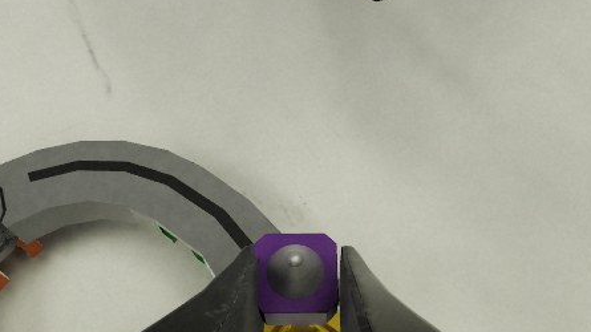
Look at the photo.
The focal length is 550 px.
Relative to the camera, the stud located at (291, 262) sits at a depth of 0.126 m.
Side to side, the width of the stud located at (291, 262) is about 0.019 m.
